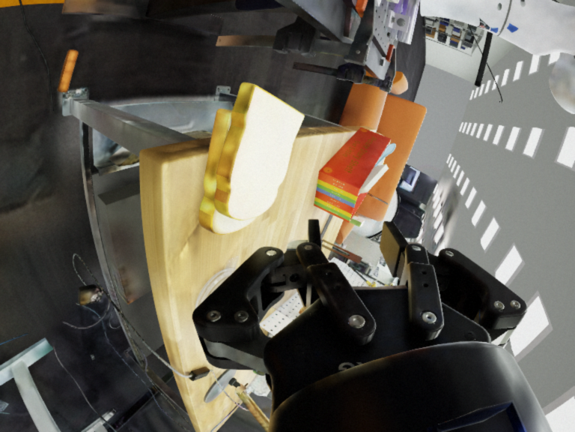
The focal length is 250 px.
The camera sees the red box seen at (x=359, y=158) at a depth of 56.0 centimeters.
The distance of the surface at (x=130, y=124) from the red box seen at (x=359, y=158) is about 47.8 centimeters.
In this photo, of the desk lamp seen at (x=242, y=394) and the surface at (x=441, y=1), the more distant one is the desk lamp seen at (x=242, y=394).
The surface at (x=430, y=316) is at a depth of 7.0 centimeters.
